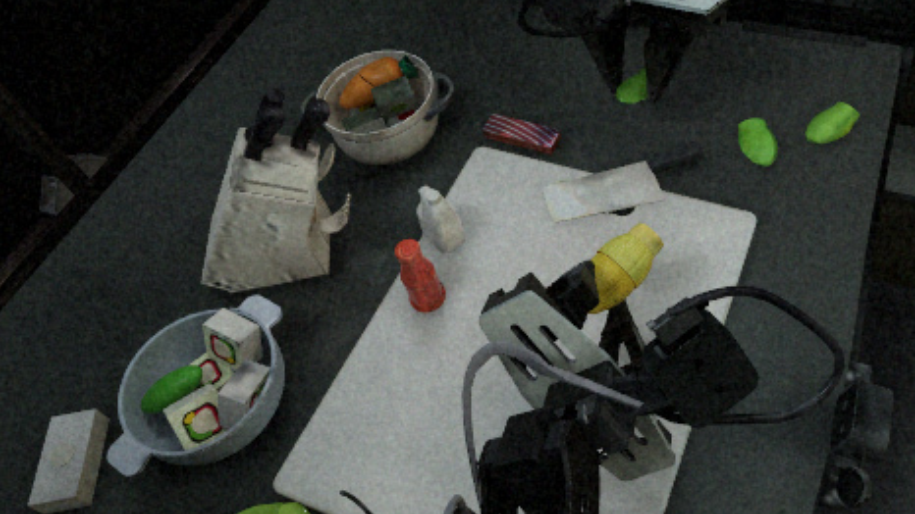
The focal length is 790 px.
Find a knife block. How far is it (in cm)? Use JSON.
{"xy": [281, 206], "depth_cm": 62.5}
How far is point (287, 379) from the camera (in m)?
0.646
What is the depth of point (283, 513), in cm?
54.3
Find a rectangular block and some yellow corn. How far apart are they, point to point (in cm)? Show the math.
Rectangular block: pixel (52, 491), depth ≈ 58.4 cm
Yellow corn: pixel (617, 271), depth ≈ 56.4 cm
Offset across the image ≈ 45.0 cm
Depth offset = 58.4 - 56.4 = 2.0 cm
Straight-line distance = √(offset across the image² + depth offset²) = √(45.0² + 2.0²) = 45.0 cm
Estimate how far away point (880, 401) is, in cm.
53.4
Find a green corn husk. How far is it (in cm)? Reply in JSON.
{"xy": [760, 148], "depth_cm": 73.5}
